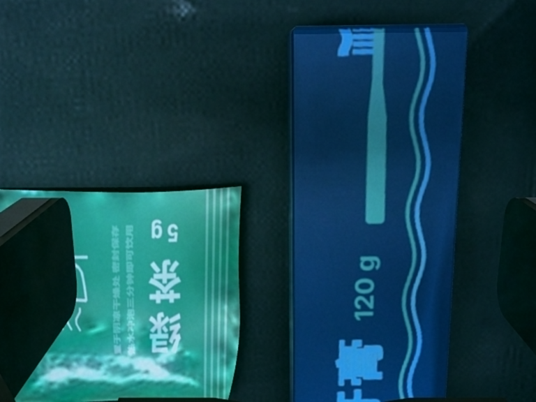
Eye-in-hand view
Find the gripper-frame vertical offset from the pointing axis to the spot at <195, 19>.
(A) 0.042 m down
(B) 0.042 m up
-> B
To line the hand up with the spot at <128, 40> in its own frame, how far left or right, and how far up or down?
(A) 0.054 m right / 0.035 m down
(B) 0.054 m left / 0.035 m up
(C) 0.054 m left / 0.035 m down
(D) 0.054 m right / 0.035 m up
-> B
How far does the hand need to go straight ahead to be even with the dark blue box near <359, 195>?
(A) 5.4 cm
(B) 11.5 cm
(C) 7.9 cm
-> C
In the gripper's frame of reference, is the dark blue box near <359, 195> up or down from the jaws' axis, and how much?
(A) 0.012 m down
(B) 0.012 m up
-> A
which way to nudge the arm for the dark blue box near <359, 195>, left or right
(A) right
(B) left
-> A
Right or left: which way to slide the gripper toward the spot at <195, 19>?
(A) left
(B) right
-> A
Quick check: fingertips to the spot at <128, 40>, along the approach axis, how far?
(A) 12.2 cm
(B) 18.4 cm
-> A
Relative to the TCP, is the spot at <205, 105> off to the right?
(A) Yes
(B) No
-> B
